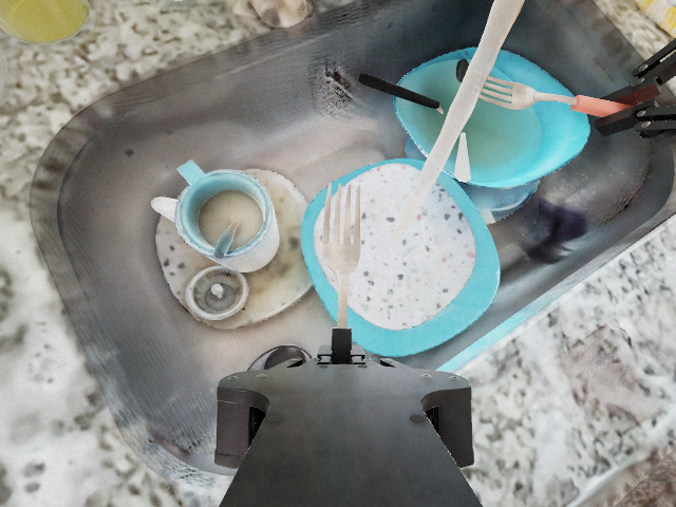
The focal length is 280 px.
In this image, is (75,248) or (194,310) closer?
(75,248)

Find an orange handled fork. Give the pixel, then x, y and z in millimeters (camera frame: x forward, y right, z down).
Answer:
(520, 93), at (225, 146, -129)

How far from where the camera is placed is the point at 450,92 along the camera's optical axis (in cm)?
36.9

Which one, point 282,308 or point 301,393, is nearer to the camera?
point 301,393

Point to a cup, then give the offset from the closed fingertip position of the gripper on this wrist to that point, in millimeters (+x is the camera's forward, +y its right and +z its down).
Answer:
(211, 194), offset (111, -125, -120)

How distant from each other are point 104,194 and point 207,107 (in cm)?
12.6

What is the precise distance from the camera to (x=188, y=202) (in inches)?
9.84

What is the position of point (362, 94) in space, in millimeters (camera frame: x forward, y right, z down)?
(383, 34, -217)

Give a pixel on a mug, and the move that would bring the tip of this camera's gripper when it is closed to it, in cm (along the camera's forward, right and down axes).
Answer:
[249, 260], offset (11.3, -8.9, -5.6)

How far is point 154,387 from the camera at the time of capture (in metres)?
0.221

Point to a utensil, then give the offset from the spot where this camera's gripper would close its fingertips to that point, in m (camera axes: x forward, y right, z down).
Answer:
(462,160), offset (0.153, 0.139, -0.168)

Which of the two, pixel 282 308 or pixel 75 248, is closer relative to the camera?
pixel 75 248

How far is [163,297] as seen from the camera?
0.303m

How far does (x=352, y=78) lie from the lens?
13.67 inches

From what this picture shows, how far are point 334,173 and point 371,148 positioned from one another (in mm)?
67

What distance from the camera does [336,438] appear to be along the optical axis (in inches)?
2.48

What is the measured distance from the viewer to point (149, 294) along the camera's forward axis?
0.282 metres

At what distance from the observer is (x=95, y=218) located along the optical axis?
25.0 cm

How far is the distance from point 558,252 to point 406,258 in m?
0.212

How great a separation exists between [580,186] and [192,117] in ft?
1.629

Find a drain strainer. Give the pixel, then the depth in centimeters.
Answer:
(225, 290), 32.3 centimeters

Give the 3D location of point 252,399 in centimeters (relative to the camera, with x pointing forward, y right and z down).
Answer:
(8.9, -2.7, 4.6)
